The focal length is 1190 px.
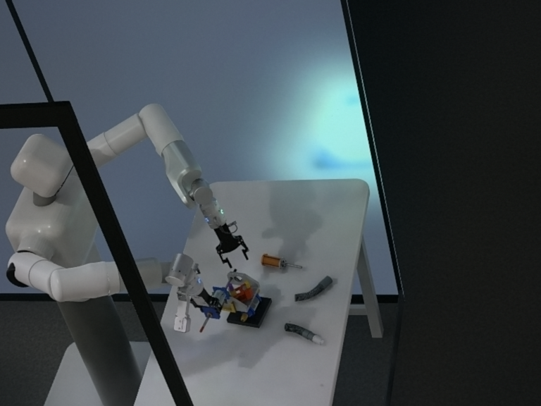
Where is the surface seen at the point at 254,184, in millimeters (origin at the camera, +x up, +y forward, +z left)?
(66, 4189, 56)

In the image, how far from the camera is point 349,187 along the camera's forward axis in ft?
13.370

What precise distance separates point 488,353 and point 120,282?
64.03 inches

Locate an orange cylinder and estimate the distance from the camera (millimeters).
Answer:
(266, 257), 3864 millimeters

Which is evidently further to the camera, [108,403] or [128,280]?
[108,403]

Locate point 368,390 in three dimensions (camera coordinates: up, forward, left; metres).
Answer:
(-0.685, 4.368, -0.360)

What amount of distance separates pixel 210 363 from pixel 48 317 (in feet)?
5.032

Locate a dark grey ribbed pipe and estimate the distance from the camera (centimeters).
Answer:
[301, 297], 372.7 centimeters

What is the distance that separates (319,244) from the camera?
153.91 inches

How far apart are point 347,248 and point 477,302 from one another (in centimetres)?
90.9

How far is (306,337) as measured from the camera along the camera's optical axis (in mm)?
3607

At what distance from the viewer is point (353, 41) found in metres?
3.792

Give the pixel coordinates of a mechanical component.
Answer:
(248, 309)

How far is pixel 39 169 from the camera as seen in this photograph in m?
3.445

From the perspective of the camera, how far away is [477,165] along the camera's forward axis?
5107 mm

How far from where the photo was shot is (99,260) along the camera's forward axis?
3848 mm

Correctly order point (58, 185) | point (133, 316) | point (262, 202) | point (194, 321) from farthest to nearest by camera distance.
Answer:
point (133, 316) → point (262, 202) → point (194, 321) → point (58, 185)

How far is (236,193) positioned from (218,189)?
0.245ft

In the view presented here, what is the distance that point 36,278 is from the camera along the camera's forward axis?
3.335m

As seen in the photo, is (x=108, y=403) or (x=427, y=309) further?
(x=427, y=309)
